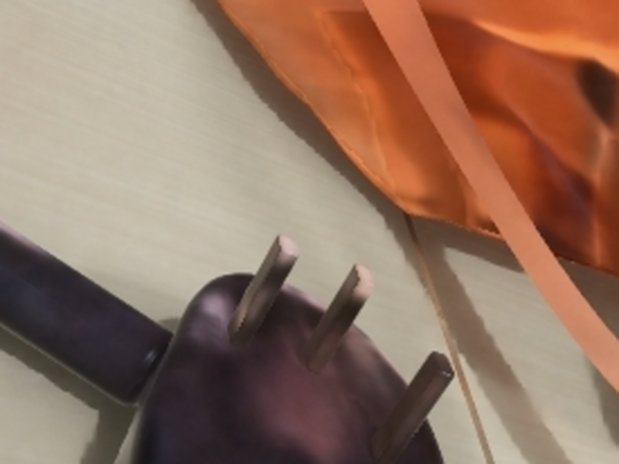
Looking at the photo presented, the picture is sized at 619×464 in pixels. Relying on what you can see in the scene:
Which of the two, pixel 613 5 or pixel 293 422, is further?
pixel 613 5

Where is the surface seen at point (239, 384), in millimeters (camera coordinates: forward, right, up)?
(139, -10, -21)

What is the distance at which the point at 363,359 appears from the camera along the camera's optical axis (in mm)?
159

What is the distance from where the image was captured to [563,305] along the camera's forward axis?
200mm

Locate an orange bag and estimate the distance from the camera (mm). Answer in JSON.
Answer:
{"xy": [500, 68], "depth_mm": 319}

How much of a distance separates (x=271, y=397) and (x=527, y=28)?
0.811 ft

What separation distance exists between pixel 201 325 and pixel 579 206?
0.560 ft

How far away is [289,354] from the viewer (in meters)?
0.150

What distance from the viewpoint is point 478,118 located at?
0.298 metres

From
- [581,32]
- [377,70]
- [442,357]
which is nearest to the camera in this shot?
[442,357]

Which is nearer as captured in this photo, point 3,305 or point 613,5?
point 3,305

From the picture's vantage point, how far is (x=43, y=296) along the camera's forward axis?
0.145 metres

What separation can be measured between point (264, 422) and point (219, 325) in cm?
2.0

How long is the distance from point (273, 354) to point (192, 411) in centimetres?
2.2

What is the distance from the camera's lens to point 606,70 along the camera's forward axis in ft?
1.128

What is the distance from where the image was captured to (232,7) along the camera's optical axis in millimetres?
310

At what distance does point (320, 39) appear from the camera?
303 mm

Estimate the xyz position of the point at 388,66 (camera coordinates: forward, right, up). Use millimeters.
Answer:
(302, 24, 49)
